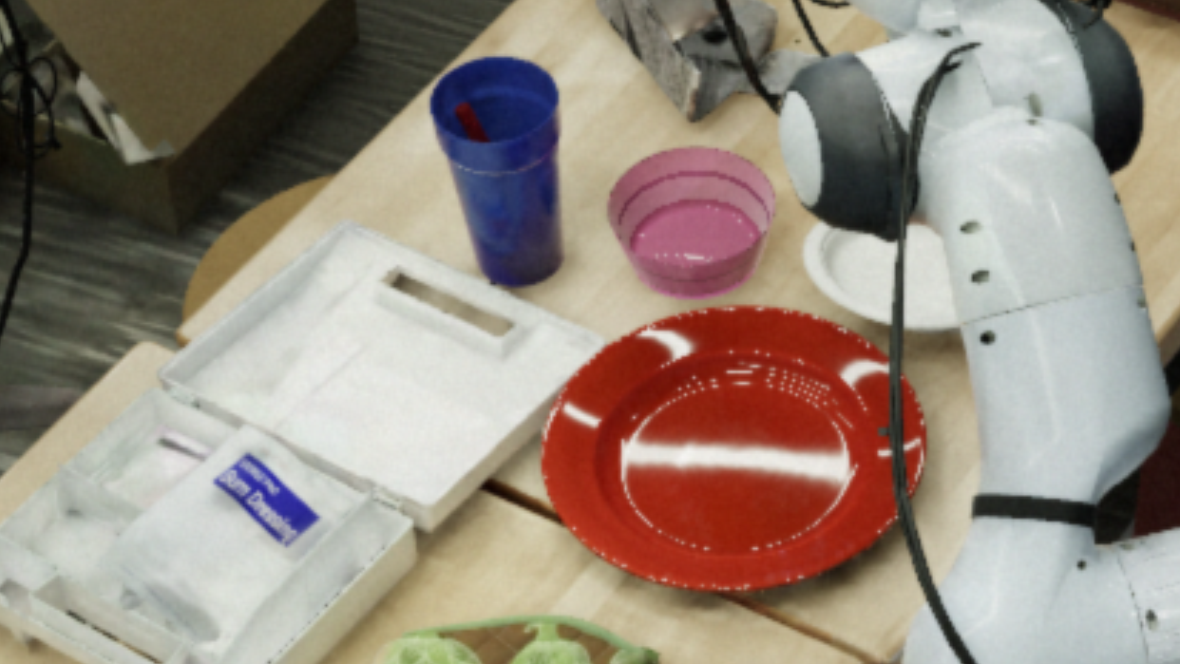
Q: Could you estimate how far the red plate at x=688, y=460 is from the camera in meters? Number only.
A: 2.48
Q: In this image, is the pink bowl narrower than 0.2 m? Answer yes or no.
A: yes
Q: Guess how far the white open case is from the lens. (Unit: meters) Number only.
A: 2.52
